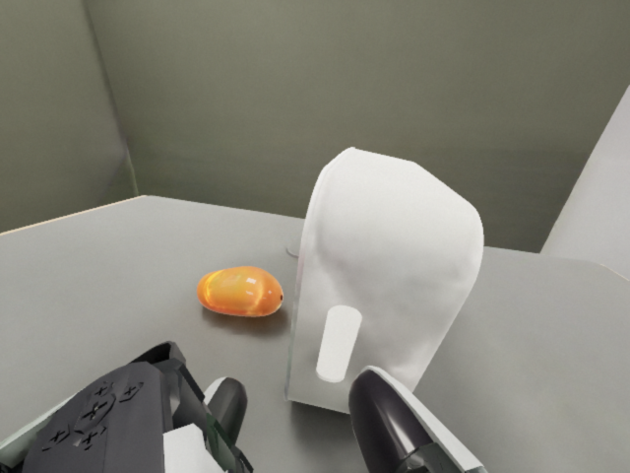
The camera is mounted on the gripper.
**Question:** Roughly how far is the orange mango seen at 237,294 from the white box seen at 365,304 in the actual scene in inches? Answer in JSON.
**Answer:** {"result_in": 7.1}

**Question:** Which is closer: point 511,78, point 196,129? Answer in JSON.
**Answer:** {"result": "point 511,78"}

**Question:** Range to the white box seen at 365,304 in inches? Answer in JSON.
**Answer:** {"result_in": 4.8}

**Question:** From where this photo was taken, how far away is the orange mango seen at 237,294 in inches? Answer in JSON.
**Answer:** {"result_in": 10.1}

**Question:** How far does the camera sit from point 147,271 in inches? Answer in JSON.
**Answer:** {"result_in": 14.3}

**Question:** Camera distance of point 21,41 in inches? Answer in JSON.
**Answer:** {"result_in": 38.5}

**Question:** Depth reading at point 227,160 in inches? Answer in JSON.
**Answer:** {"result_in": 49.4}

